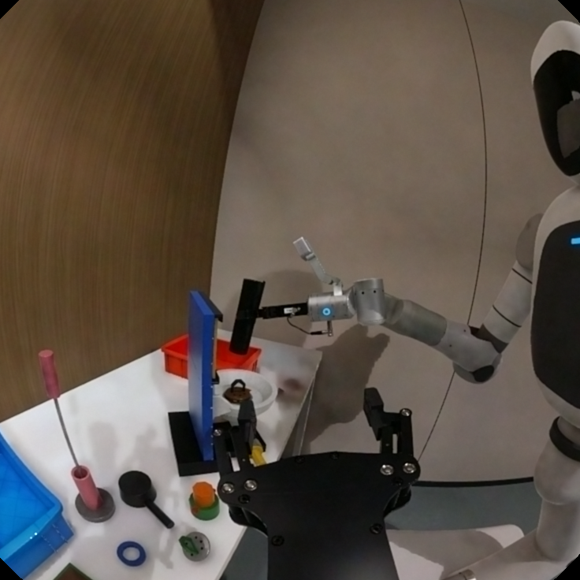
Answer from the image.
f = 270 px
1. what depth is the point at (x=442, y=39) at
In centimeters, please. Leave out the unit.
72.1
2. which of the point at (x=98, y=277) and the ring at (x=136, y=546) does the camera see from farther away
point at (x=98, y=277)
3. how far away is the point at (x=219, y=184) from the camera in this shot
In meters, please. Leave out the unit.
1.030
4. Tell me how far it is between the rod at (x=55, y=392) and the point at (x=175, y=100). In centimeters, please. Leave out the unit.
83.3
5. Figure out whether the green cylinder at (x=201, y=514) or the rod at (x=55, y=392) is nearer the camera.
rod
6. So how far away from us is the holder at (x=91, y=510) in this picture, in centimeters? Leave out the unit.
21.1
